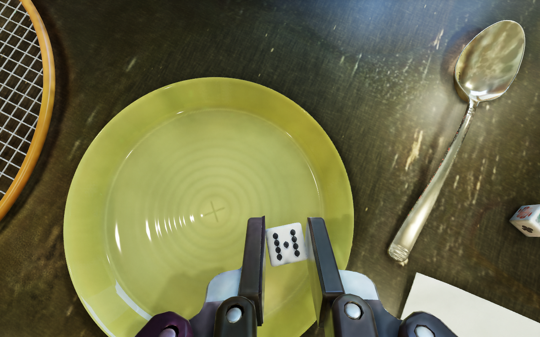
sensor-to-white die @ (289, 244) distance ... 0.115 metres.
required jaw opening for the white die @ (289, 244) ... 0.016 metres.
